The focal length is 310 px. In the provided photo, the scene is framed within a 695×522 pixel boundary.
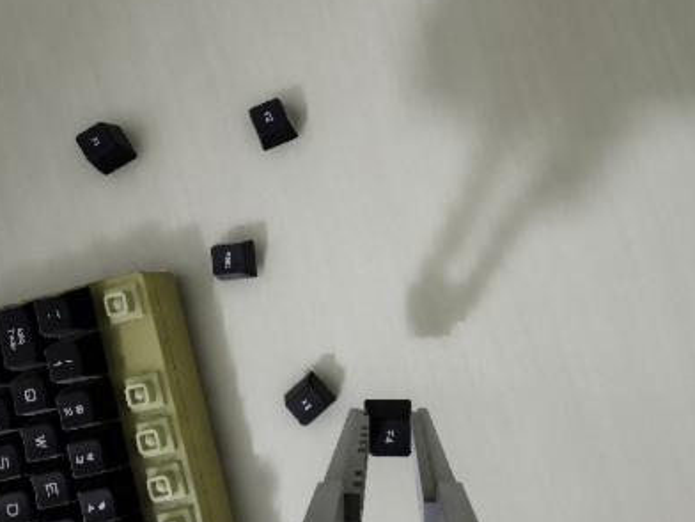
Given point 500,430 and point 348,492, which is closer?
point 348,492

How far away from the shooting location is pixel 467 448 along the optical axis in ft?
0.47

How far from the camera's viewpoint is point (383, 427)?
0.11m

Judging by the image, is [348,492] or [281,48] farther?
[281,48]

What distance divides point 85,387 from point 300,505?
10.4 cm

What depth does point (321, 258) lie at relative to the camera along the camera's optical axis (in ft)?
0.50

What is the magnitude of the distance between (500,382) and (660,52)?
0.18 meters

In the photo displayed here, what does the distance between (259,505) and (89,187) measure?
17.1 centimetres

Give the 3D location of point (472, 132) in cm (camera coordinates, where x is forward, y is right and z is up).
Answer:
(14.4, 6.2, 6.2)

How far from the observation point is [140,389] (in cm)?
13.9

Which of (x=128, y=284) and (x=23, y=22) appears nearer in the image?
(x=128, y=284)

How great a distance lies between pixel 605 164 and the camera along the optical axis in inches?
5.32

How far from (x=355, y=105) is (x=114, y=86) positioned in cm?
11.7

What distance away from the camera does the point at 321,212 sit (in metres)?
0.15

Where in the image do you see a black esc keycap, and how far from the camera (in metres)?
(229, 256), 0.148 metres

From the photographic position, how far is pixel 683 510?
5.04 inches

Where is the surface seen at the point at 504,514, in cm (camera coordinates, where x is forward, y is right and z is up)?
(13.9, 7.5, -11.8)

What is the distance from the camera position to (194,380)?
15.4cm
